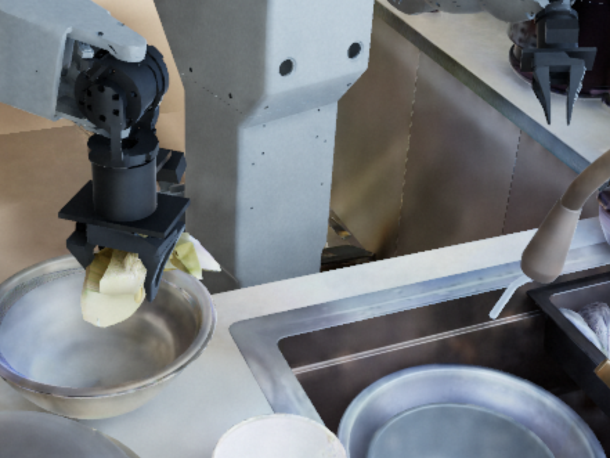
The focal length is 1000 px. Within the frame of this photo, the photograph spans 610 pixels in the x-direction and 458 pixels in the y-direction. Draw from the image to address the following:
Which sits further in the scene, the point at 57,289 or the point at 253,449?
the point at 57,289

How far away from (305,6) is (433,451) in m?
0.619

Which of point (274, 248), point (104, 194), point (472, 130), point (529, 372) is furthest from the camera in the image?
point (472, 130)

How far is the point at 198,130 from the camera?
1521 millimetres

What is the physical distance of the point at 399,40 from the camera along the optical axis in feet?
7.616

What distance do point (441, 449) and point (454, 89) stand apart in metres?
0.982

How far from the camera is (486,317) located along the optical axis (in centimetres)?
139.1

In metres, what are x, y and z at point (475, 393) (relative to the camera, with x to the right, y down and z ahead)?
(0.233, 0.225, 1.376)

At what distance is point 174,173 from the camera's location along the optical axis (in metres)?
0.984

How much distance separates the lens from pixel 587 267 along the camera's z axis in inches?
56.08

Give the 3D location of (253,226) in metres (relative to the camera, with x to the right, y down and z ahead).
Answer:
(-0.078, -0.004, 1.532)

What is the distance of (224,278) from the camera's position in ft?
5.301

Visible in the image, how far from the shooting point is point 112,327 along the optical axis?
4.040 ft

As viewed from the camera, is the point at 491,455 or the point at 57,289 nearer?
the point at 57,289

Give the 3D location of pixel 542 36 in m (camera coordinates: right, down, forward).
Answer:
(0.339, -0.274, 1.416)

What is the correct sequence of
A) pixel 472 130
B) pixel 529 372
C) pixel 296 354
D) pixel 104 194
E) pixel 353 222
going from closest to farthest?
pixel 104 194, pixel 296 354, pixel 529 372, pixel 472 130, pixel 353 222

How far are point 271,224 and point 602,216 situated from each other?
1.624ft

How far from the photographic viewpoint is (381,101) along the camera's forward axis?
96.96 inches

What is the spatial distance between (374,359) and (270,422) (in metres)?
0.321

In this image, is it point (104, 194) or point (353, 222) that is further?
point (353, 222)

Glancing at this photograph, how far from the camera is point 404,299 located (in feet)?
4.384

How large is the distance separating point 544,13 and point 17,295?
0.817m

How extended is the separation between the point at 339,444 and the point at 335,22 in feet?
1.996
